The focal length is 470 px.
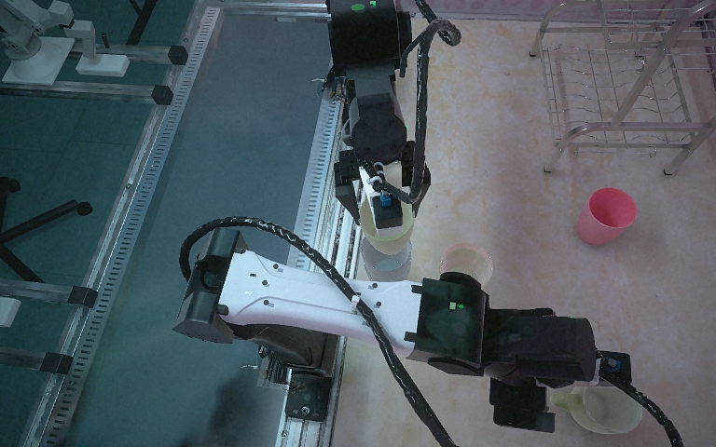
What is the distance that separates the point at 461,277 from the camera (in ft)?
1.484

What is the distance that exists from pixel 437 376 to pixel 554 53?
77.7cm

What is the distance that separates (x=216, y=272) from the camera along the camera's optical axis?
1.453ft

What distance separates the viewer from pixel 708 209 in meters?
0.897

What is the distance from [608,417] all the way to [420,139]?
2.046ft

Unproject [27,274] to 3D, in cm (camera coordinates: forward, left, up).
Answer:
(169.6, 118.1, -18.2)

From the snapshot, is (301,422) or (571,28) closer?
(301,422)

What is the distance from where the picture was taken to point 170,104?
1114 millimetres

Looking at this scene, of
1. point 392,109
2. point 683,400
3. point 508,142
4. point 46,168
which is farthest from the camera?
point 46,168

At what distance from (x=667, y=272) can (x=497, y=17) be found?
2.340 feet

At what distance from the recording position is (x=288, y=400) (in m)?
0.802

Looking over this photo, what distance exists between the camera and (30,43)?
3.642ft

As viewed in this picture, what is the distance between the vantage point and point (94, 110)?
214.7 cm

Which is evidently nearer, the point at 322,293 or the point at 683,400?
the point at 322,293

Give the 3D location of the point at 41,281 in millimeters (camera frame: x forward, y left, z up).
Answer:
(1695, 1131, -208)

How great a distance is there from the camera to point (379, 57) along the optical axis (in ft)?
1.672

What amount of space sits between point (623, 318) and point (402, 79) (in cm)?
67.0
